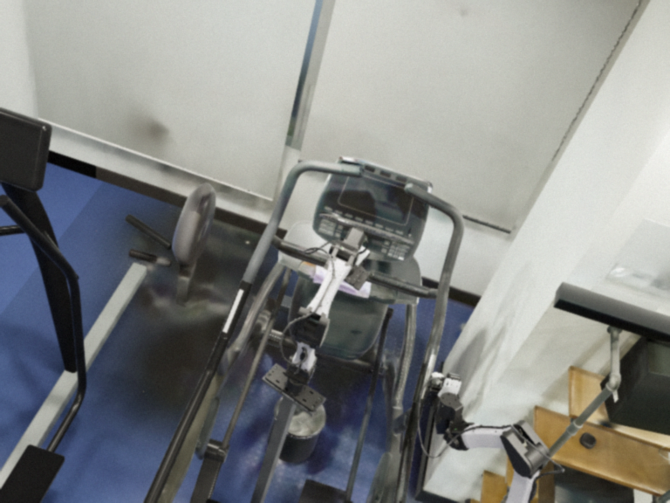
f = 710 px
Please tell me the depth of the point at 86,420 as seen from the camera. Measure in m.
3.25 meters.
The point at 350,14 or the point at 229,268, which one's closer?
The point at 350,14.
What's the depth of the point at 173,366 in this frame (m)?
3.54 meters.
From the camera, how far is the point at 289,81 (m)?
3.45 meters.
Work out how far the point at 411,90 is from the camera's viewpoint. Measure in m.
3.30 meters.
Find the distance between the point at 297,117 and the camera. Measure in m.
3.65 meters.
